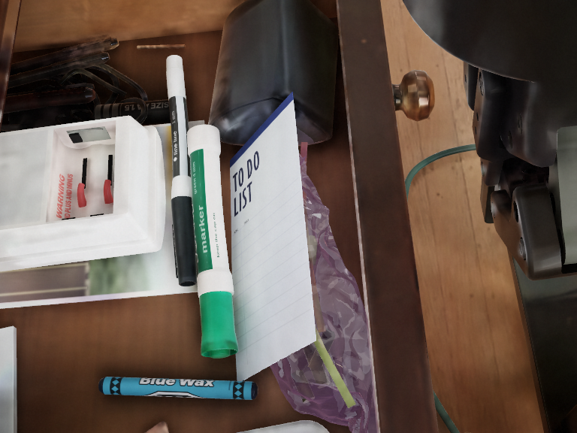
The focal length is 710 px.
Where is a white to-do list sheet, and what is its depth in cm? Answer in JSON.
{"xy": [261, 180], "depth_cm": 35.9}
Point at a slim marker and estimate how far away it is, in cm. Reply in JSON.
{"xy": [179, 129], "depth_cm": 38.6}
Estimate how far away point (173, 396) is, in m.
0.34
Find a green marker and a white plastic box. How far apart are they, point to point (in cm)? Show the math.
Green marker: at (208, 215), depth ~ 35.9 cm
White plastic box: at (88, 180), depth ~ 36.6 cm
Difference in the image plane ~ 6.5 cm
Depth difference = 36.6 - 35.9 = 0.7 cm
Total distance = sqrt(difference in the image plane**2 + depth difference**2) = sqrt(6.5**2 + 0.7**2) = 6.5 cm
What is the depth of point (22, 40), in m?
0.45
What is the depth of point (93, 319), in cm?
36.5
